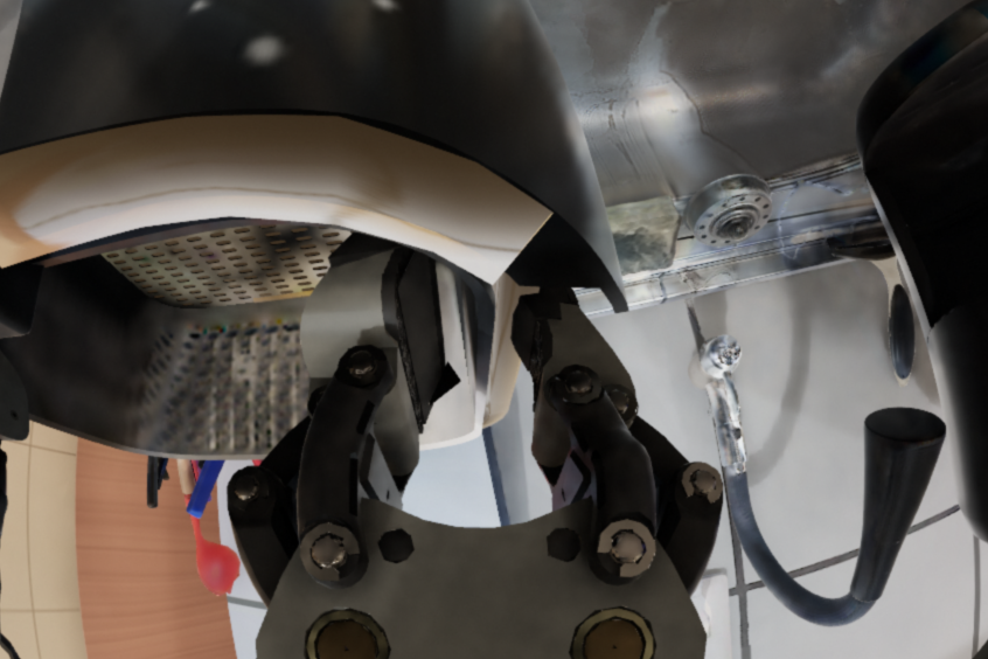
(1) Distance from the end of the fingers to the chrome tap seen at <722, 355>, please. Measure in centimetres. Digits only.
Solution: 28.1
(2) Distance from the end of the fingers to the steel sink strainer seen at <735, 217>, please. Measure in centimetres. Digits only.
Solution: 28.5
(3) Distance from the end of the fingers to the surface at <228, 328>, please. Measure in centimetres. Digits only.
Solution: 21.8
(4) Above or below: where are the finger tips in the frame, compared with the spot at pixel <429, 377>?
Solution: above
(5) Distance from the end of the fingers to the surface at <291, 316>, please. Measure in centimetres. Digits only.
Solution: 18.9
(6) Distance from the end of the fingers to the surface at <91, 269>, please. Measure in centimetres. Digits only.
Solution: 22.7
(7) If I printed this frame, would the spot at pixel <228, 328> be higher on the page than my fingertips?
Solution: no
